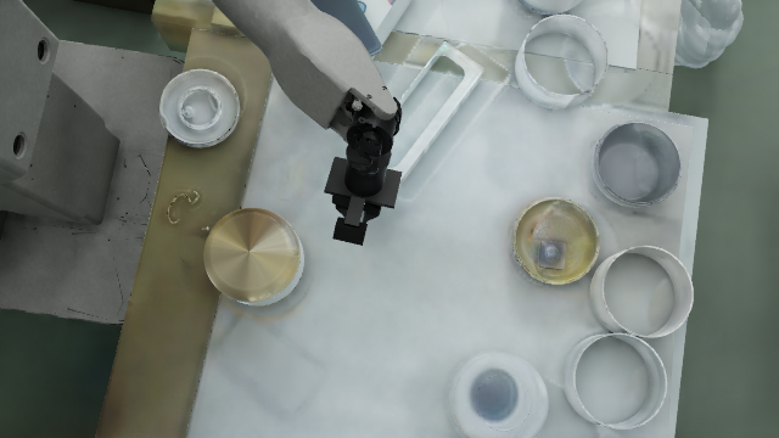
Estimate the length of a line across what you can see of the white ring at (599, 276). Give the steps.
Actual size ≈ 15.4 cm
Opposite edges: (590, 292), (693, 292)
Apparent size = 693 - 590 = 103 px
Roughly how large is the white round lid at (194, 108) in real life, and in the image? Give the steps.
Actual size ≈ 13.3 cm
Opposite edges: (158, 108), (239, 108)
Apparent size = 239 - 158 = 81 px
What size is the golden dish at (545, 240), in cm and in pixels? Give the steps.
Actual size ≈ 14.1 cm
Opposite edges: (524, 209), (587, 272)
Apparent size = √((587 - 524)² + (272 - 209)²) = 89 px
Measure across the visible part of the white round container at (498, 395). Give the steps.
Actual size ≈ 13.8 cm
Opposite edges: (454, 395), (547, 395)
Apparent size = 547 - 454 = 93 px
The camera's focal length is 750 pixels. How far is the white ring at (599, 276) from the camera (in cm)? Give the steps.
Depth = focal length × actual size / apparent size = 750 × 15.4 / 103 = 112.1 cm
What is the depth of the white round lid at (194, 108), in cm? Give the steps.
Depth = focal length × actual size / apparent size = 750 × 13.3 / 81 = 123.1 cm
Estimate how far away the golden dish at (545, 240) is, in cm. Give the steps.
Depth = focal length × actual size / apparent size = 750 × 14.1 / 89 = 118.8 cm
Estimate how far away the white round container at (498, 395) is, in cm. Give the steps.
Depth = focal length × actual size / apparent size = 750 × 13.8 / 93 = 111.3 cm
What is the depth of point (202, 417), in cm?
115.9
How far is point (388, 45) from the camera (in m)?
1.29
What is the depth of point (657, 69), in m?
1.29
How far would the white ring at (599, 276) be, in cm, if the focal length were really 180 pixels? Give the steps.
Depth = focal length × actual size / apparent size = 180 × 15.4 / 103 = 26.9 cm
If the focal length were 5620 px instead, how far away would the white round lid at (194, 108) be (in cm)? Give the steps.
Depth = focal length × actual size / apparent size = 5620 × 13.3 / 81 = 922.8 cm
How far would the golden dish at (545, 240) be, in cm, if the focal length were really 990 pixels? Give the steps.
Depth = focal length × actual size / apparent size = 990 × 14.1 / 89 = 156.8 cm
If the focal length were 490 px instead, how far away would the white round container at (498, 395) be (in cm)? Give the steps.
Depth = focal length × actual size / apparent size = 490 × 13.8 / 93 = 72.7 cm
